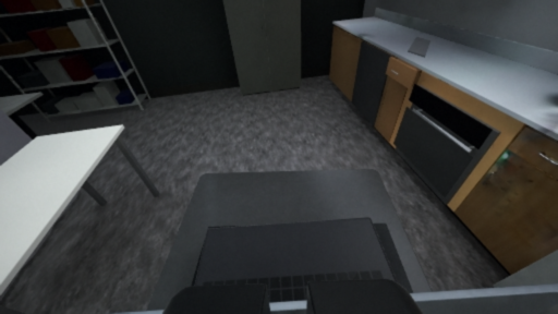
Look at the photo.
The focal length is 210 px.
Question: So how far away from us is the kitchen drawer @ (529, 147) in this picture? Give it in cm. Round it.
Answer: 104

Question: Estimate the extra distance from the camera to the surface at (441, 225) compared with the surface at (478, 83). Give it in cm. Round it.
Answer: 26

Question: Verify: the surface at (98, 280) has smaller depth from the camera than the surface at (554, 189). (Y/N)
Answer: N.

Question: What distance separates the surface at (554, 118) from the camera? Give it in cm. Round it.
Answer: 100

Question: Depth to the surface at (218, 239), please. Give it in cm. Round it.
Answer: 42

